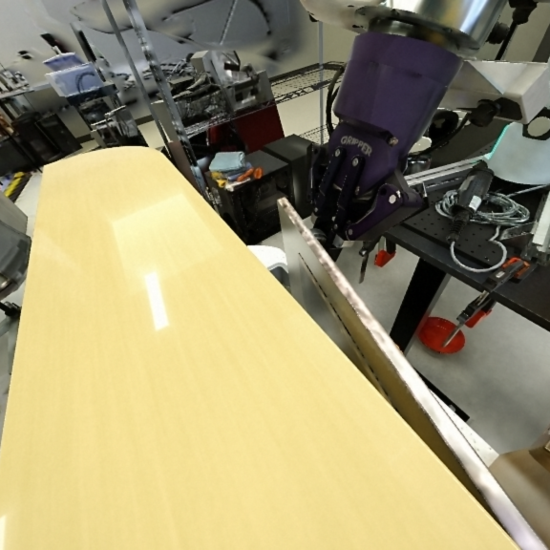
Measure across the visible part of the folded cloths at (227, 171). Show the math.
Real size ≈ 21.2 cm
Edge pixels: (214, 180), (245, 159)
Size in the image = √((245 - 214)² + (180 - 159)²) = 37 px
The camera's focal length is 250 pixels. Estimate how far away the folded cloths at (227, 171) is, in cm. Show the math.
Depth = focal length × real size / size in the image = 250 × 21.2 / 37 = 143.2 cm
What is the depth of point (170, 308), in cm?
15.3
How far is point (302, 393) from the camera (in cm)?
11.1
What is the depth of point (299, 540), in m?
0.081
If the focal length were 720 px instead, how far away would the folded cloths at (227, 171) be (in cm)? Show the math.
Depth = focal length × real size / size in the image = 720 × 21.2 / 37 = 412.5 cm
